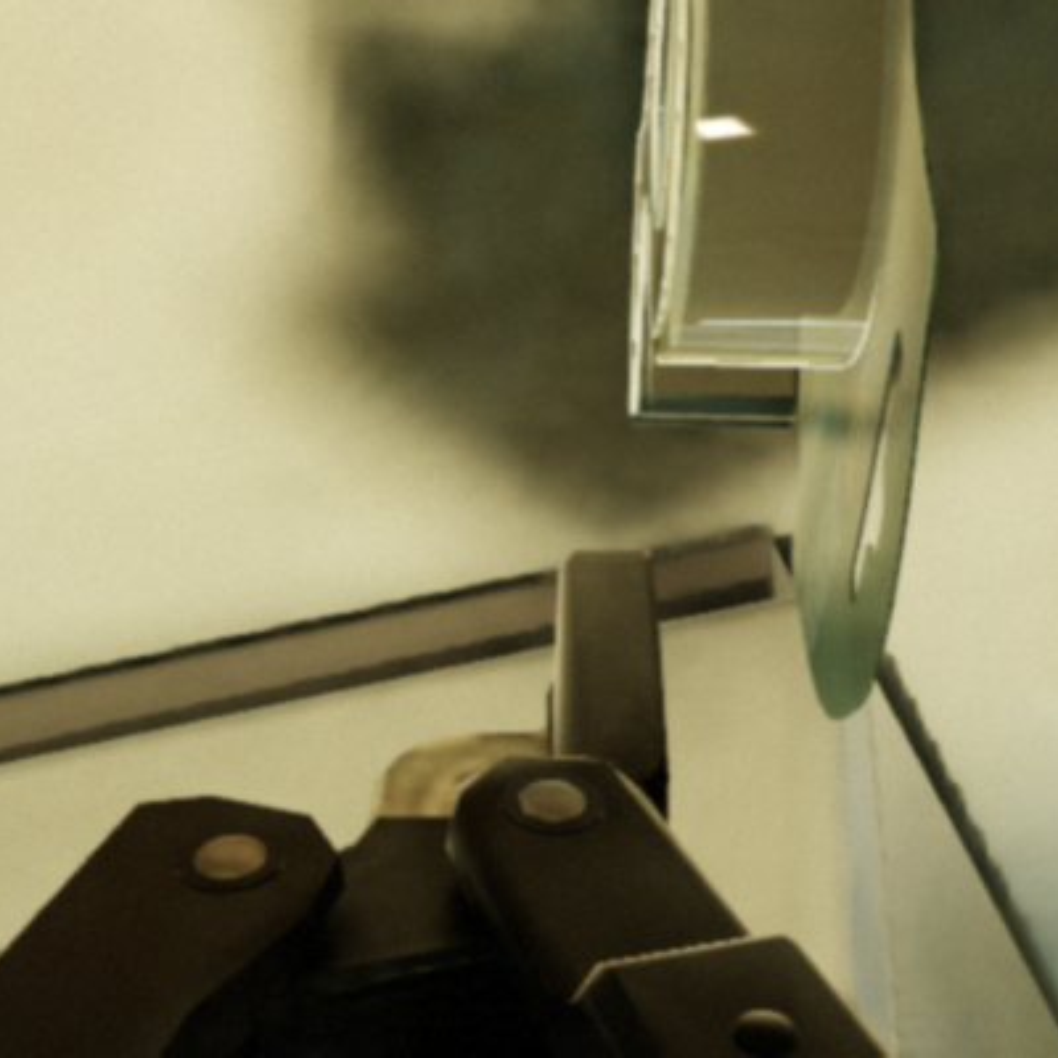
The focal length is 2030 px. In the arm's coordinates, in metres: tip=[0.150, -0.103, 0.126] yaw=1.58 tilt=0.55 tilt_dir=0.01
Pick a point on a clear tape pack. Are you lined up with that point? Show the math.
Clear tape pack: pixel (826, 260)
Spot straight below the gripper: (867, 133)
Offset right in the image ~ -0.003 m
Offset up in the image ~ -0.013 m
Image right, in the arm's axes = (cos(yaw), sin(yaw)) = (cos(1.58), sin(1.58)) = (-0.009, 1.000)
Image up, in the arm's axes = (-sin(yaw), cos(yaw)) = (-1.000, -0.009)
Move = offset right * image right + offset up * image up = -0.003 * (-0.009, 1.000) + (-0.013) * (-1.000, -0.009) = (0.013, -0.003) m
Target = tip + move = (0.150, -0.103) + (0.013, -0.003) = (0.163, -0.106) m
Length of the move = sqrt(0.013**2 + (-0.003)**2) = 0.013 m
Lined up (within 0.02 m)? 0.013 < 0.02, so yes
